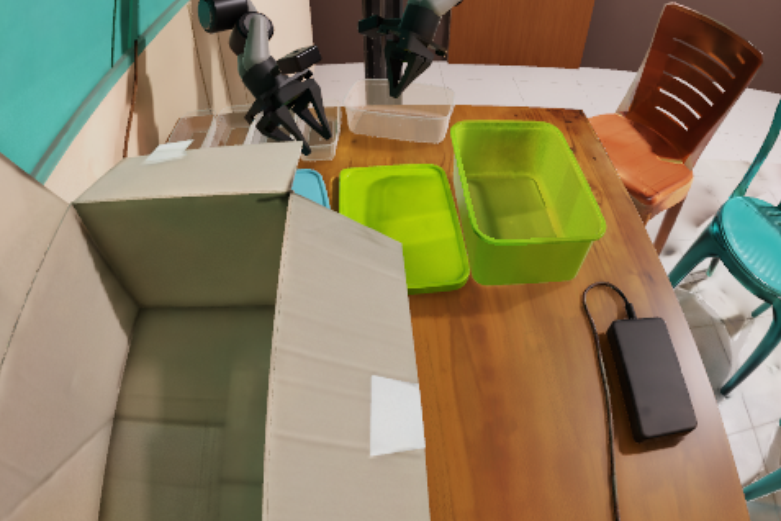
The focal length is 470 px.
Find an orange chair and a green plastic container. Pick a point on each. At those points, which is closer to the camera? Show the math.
Orange chair: pixel (631, 138), depth ≈ 137.3 cm
Green plastic container: pixel (518, 171), depth ≈ 71.3 cm
Depths: 71.3 < 137.3
Closer: green plastic container
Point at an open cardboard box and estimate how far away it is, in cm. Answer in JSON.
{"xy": [207, 353], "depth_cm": 49.4}
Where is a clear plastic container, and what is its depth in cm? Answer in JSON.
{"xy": [436, 104], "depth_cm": 81.0}
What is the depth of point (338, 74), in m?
2.459
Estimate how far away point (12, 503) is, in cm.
24.2
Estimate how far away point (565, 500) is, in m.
0.397
